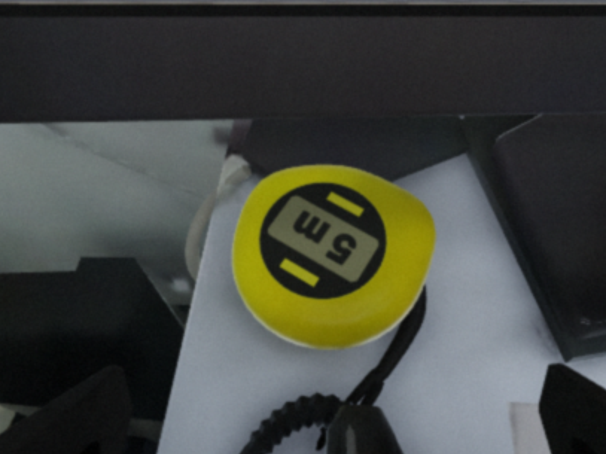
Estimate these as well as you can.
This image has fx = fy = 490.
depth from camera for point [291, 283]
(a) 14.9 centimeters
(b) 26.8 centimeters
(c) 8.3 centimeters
a
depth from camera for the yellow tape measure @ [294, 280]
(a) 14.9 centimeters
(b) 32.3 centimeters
a
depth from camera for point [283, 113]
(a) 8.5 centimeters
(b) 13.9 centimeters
a
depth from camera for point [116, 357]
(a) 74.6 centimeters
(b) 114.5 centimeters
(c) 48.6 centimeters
c
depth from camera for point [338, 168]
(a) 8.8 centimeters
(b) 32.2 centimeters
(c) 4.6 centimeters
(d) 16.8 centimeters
d
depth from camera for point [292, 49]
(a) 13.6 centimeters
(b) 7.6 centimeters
b
